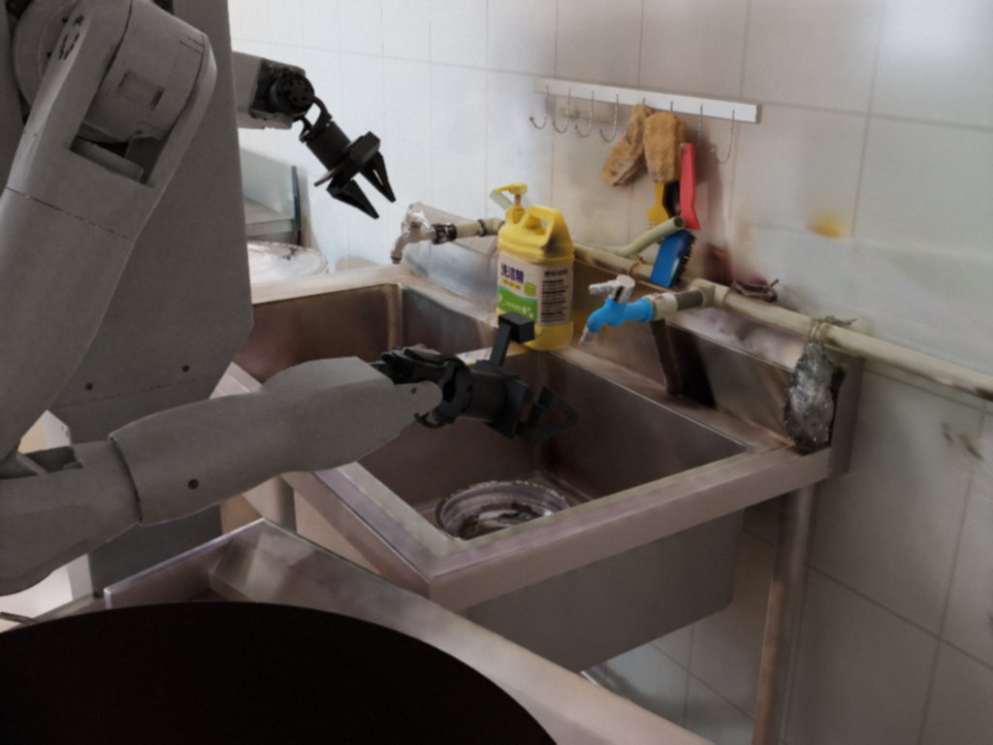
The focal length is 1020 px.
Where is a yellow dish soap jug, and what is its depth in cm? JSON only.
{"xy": [525, 260], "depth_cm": 157.9}
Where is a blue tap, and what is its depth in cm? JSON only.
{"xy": [633, 310], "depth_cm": 128.0}
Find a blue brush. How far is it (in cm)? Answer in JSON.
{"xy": [666, 254], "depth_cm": 142.1}
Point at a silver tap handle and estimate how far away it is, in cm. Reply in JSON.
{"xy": [622, 295], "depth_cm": 124.5}
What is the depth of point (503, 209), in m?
1.764
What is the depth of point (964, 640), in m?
1.207
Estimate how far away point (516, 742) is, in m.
0.618
